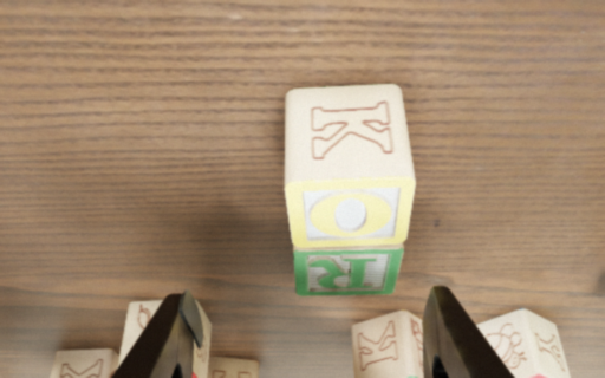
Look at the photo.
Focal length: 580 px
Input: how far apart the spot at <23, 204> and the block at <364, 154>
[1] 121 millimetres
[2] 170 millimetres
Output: [1]
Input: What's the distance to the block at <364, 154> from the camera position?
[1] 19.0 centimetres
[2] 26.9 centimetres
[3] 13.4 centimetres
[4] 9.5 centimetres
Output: [3]
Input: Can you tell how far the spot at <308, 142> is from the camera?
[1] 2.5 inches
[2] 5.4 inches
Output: [2]
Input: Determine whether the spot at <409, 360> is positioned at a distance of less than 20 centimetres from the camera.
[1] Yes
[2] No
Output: [2]
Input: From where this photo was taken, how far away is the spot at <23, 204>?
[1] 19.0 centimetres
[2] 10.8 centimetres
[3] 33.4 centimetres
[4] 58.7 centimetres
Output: [1]
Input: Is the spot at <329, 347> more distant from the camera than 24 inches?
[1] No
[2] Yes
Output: [1]
